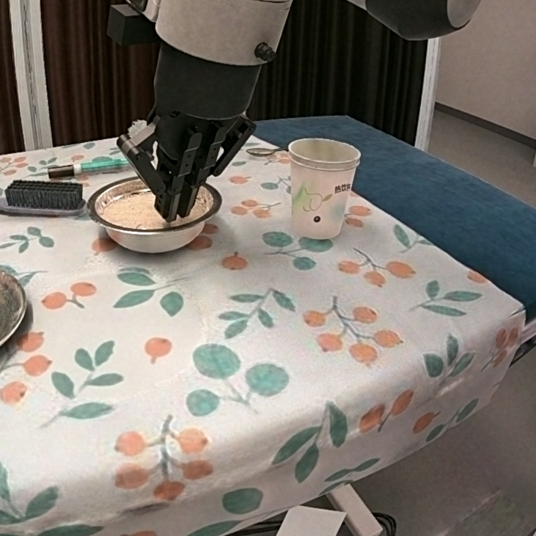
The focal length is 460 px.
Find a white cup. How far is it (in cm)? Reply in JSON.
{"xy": [309, 191], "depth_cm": 43.1}
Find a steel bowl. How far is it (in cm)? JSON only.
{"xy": [122, 237], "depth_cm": 41.5}
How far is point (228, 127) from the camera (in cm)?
37.6
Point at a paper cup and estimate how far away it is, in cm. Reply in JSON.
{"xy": [347, 158], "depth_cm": 45.8}
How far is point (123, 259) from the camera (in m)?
0.420
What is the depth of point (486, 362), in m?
0.323
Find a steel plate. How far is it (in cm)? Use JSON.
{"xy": [5, 300], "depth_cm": 35.5}
